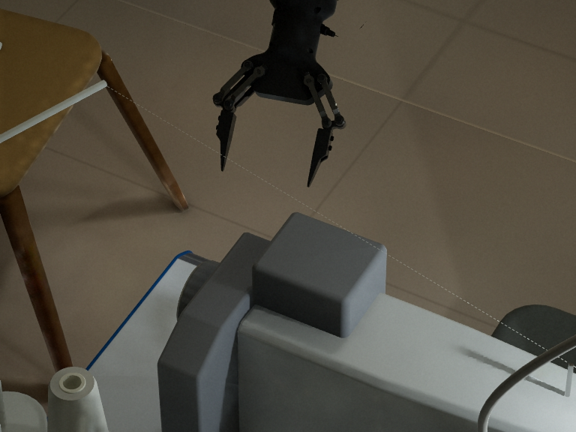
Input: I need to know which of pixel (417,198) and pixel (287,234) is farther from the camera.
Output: Between pixel (417,198) and pixel (287,234), the greater distance from the camera belongs to pixel (417,198).
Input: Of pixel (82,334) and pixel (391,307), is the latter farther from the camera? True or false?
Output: false
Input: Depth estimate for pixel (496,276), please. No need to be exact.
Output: Along the camera's viewing axis, pixel (496,276) is 3.5 m out.
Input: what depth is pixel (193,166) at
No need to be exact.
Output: Along the camera's viewing axis, pixel (193,166) is 3.7 m out.
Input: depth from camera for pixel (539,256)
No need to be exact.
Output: Pixel (539,256) appears at a camera distance of 3.6 m.
